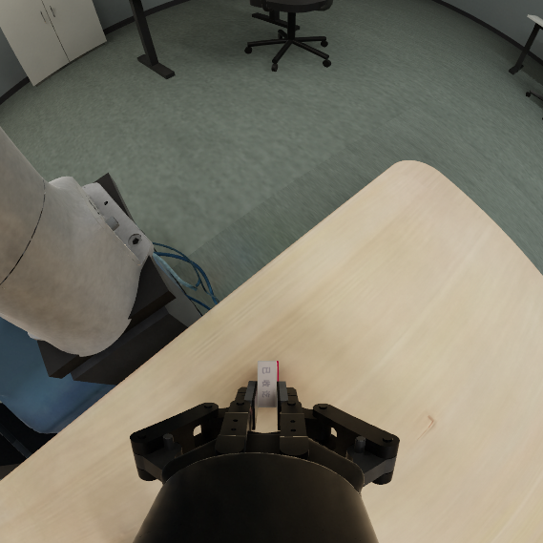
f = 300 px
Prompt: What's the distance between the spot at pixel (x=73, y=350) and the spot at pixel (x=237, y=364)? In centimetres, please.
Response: 16.8 centimetres

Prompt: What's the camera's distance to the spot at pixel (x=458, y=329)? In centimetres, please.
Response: 27.0 centimetres

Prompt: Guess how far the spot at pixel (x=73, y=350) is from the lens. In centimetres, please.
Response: 24.2 centimetres

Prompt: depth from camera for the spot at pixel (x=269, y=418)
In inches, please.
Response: 9.7 inches

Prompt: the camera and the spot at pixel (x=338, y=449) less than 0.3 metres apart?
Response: Yes

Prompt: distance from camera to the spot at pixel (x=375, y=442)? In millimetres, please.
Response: 115 millimetres

